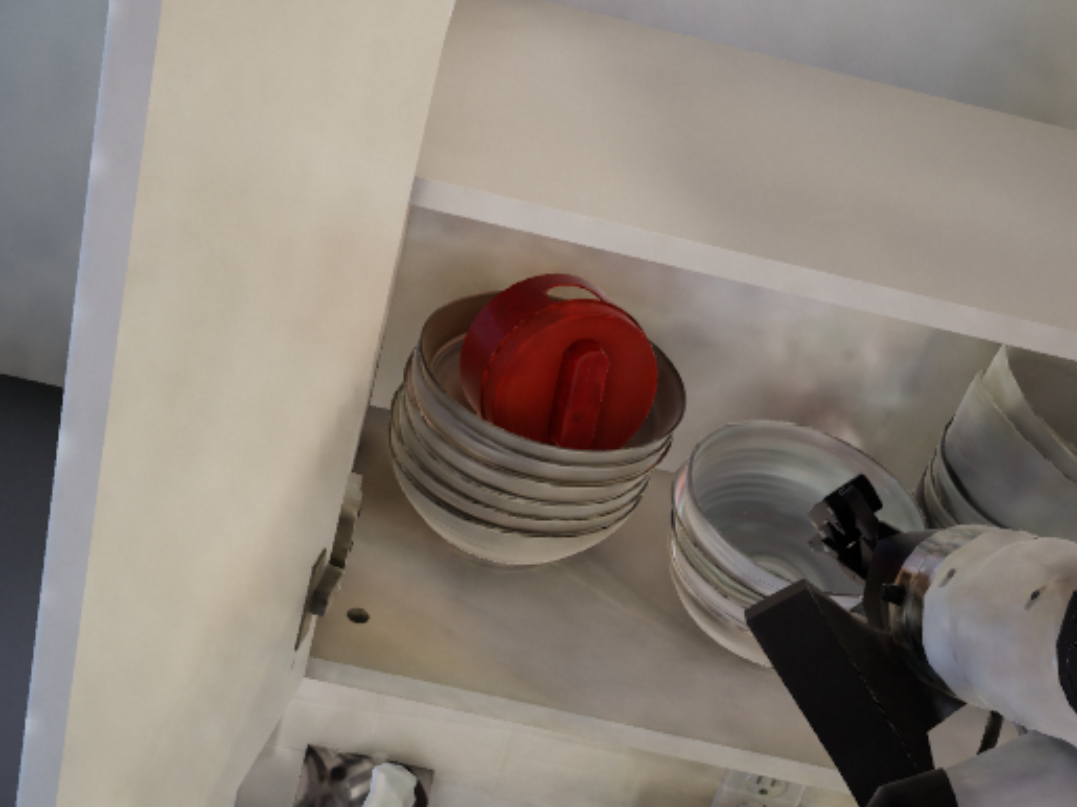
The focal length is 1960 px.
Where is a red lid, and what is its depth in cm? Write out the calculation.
Location: (523, 358)
Endpoints: (474, 319), (650, 407)
Apparent size = √((650 − 474)² + (407 − 319)²) = 197 px
Physical size ≈ 13.2 cm
Depth = focal length × physical size ÷ apparent size = 1960 × 13.2 ÷ 197 = 131.3 cm
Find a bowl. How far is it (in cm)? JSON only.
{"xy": [1000, 458], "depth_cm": 128.4}
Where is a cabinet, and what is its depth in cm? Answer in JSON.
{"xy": [180, 454], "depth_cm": 78.9}
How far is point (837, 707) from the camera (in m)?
0.99
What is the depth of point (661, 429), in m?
1.31
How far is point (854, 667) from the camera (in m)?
0.98
